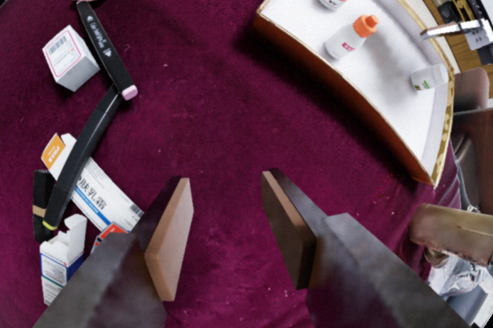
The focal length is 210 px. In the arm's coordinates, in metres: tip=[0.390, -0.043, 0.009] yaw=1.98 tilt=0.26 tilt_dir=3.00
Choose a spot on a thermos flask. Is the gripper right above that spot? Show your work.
Thermos flask: at (434, 229)
Going straight down, the gripper lands at: (209, 171)
Gap right in the image ~ 0.286 m
Gap up in the image ~ -0.114 m
Image right, in the arm's axes = (cos(yaw), sin(yaw)) = (cos(1.98), sin(1.98)) = (-0.398, 0.917)
Image up, in the arm's axes = (-sin(yaw), cos(yaw)) = (-0.917, -0.398)
Move = gap right * image right + gap up * image up = 0.286 * (-0.398, 0.917) + (-0.114) * (-0.917, -0.398) = (-0.009, 0.308) m
New position = tip + move = (0.390, -0.043) + (-0.009, 0.308) = (0.381, 0.265) m
Length of the move = sqrt((-0.009)**2 + 0.308**2) = 0.308 m
Lined up (within 0.02 m)? 0.308 >= 0.02, so no
